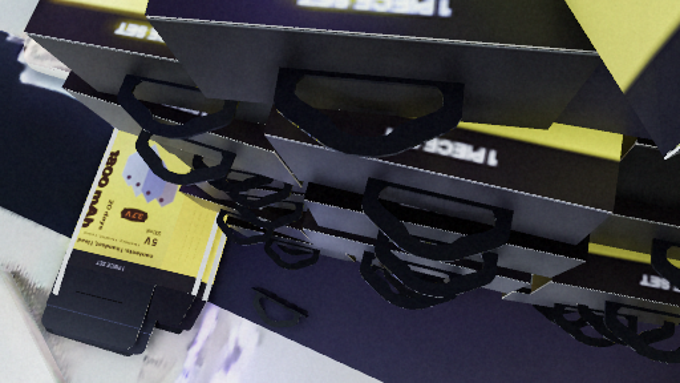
[request] Please report the distance between the lens and the flat yellow black box at [185, 325]. (Unit: m) A rough figure will do. Number only.
[reply] 0.51
[request] As seen in the photo, which lies farther from the camera: point [262, 48] or point [626, 67]?
[reply] point [262, 48]
[request] How far away does point [144, 330] sit from the point where this was shot (m)? A rough figure will do. Number only.
[reply] 0.51
